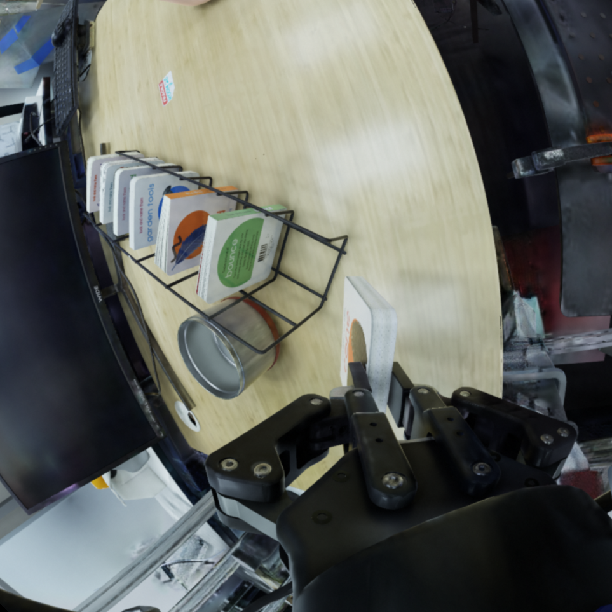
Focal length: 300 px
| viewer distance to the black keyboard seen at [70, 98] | 0.384 metres |
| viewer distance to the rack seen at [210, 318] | 0.277 metres |
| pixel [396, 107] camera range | 0.217 metres |
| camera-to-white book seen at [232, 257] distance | 0.278 metres |
